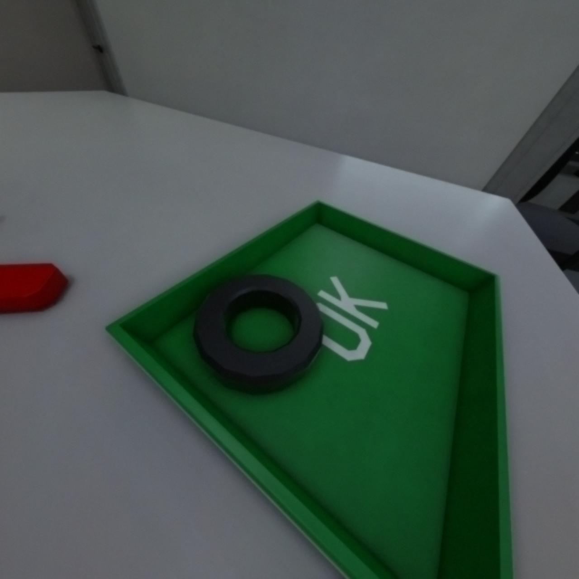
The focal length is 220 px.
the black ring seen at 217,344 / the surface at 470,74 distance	31.5 cm
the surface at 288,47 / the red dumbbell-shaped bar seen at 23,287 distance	32.6 cm
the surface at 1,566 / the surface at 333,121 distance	36.0 cm
